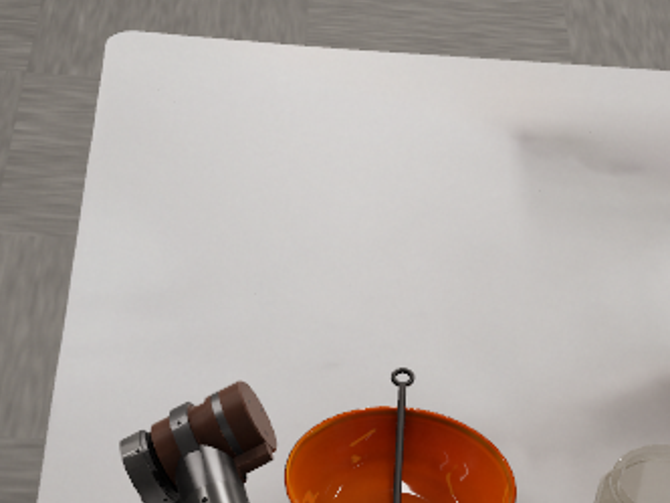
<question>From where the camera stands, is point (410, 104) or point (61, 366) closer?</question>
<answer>Point (61, 366).</answer>
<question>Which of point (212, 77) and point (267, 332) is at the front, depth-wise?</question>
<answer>Point (267, 332).</answer>
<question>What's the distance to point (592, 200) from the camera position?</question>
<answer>2.39 m.</answer>
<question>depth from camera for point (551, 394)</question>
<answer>2.11 m.</answer>
